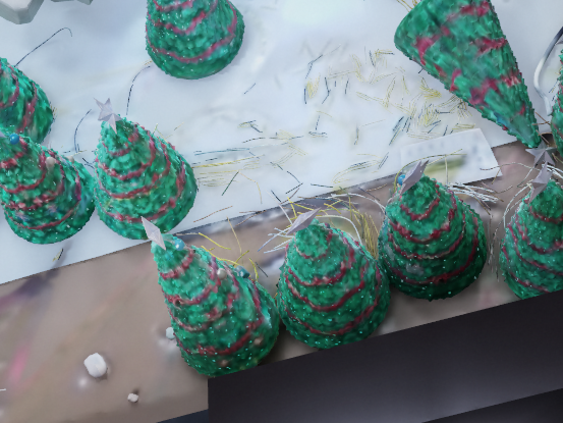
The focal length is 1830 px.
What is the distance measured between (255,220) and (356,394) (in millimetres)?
287

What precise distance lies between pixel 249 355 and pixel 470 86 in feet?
1.10

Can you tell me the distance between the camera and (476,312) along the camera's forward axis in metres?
1.58

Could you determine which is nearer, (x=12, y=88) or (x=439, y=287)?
(x=439, y=287)

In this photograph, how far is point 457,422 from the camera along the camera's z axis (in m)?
1.55

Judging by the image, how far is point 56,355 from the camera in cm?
176.7

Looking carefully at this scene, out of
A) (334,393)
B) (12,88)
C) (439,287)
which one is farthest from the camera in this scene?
(12,88)

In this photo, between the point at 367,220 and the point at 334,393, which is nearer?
the point at 334,393

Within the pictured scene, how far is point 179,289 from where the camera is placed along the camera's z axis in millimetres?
1623

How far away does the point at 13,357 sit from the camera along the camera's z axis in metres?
1.78

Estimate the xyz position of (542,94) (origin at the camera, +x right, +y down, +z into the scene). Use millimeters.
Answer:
(251, -113, 1779)

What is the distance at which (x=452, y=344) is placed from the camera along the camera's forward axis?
1.57 metres

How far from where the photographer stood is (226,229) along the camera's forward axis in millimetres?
1797

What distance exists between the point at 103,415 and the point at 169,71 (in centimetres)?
37.2

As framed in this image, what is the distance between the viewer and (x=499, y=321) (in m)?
1.57

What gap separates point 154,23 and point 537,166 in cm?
40.5

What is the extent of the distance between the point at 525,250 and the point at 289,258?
20.7cm

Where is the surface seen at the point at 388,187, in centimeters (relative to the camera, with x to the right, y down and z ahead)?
(10.3, -2.4, 178.0)

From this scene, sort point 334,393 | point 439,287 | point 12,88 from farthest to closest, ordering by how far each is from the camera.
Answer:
point 12,88 → point 439,287 → point 334,393

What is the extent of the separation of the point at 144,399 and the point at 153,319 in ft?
0.27

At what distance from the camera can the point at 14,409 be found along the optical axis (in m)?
1.75

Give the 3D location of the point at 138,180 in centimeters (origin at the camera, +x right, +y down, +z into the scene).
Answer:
(-13.5, -2.9, 173.5)
